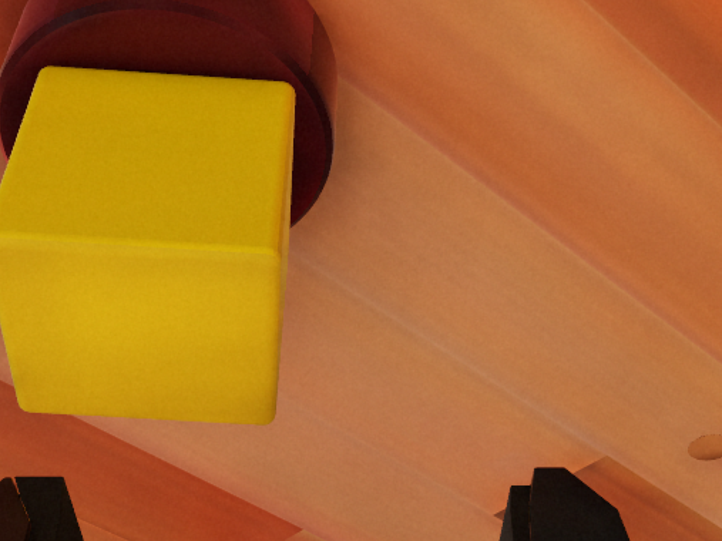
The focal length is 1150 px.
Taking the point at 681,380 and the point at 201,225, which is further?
the point at 681,380

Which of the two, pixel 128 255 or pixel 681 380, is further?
pixel 681 380

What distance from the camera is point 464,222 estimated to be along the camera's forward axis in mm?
174

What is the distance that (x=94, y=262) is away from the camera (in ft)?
0.376

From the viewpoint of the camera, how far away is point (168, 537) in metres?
0.241

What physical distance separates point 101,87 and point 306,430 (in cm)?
9.9

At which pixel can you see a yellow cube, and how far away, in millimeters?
[160, 218], 116 millimeters

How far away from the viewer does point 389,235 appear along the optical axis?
6.95 inches

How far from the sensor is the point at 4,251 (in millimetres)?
114

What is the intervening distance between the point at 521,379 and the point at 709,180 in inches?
2.04

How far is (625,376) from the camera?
0.200 m

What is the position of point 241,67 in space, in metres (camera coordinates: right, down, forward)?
(-0.014, -0.023, 0.133)

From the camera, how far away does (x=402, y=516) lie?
0.233m

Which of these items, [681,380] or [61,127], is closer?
[61,127]

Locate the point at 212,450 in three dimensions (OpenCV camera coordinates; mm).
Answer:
(-28, 34, 218)

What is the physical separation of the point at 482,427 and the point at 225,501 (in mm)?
56

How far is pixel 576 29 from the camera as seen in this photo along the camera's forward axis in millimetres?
149

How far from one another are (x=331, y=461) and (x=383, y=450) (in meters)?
0.011
